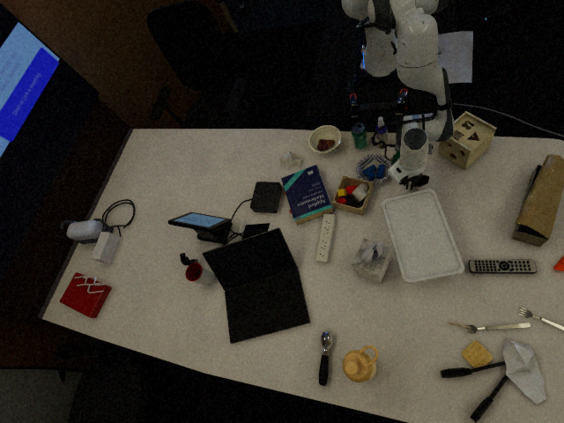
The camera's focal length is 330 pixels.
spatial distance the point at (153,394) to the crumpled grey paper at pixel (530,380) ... 2.04 metres
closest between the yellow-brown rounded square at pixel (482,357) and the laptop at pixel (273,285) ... the yellow-brown rounded square
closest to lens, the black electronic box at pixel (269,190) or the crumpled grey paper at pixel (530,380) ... the crumpled grey paper
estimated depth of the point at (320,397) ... 1.16 metres
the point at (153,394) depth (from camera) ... 2.11 metres
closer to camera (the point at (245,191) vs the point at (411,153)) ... the point at (411,153)
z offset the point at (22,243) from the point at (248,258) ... 0.27 metres
